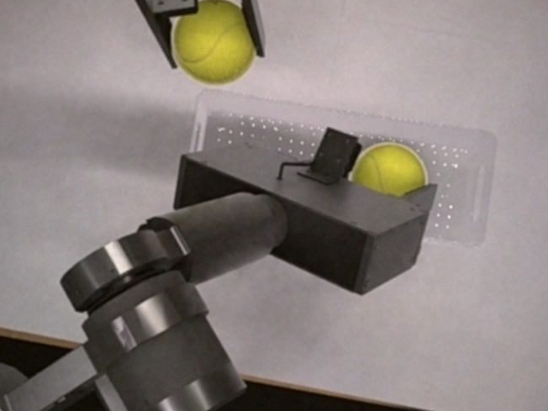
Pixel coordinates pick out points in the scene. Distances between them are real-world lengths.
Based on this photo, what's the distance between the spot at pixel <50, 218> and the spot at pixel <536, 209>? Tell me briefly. That's roughly 0.448 metres.
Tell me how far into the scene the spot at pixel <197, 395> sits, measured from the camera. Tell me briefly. The spot at pixel <197, 395> sits about 0.390 metres away.
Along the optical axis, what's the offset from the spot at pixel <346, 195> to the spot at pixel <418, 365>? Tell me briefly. Around 0.159 metres deeper.
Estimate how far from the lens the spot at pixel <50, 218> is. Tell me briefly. It's roughly 0.729 metres from the lens.
